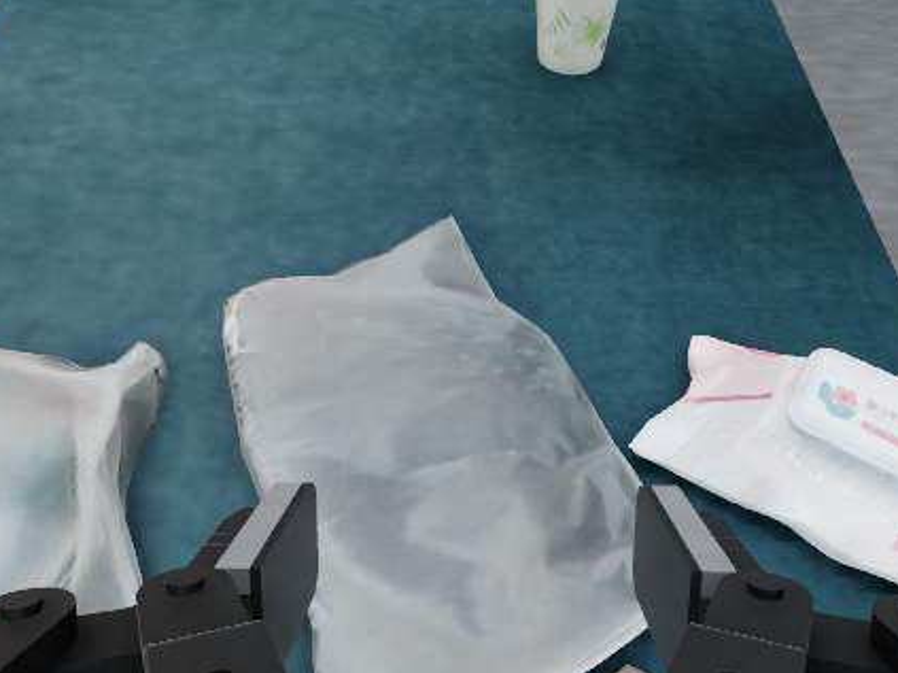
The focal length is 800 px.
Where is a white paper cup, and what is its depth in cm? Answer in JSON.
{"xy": [576, 20], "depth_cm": 60.9}
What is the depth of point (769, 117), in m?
0.62
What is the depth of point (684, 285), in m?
0.50
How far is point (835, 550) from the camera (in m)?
0.37
